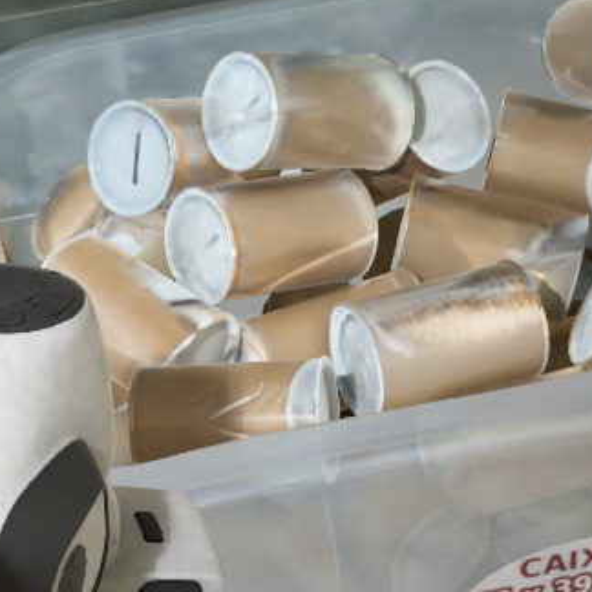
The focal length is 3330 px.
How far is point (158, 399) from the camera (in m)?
1.686
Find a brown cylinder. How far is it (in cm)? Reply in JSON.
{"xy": [366, 94], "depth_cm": 180.8}
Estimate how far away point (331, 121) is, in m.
1.793
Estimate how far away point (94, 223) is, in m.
1.875
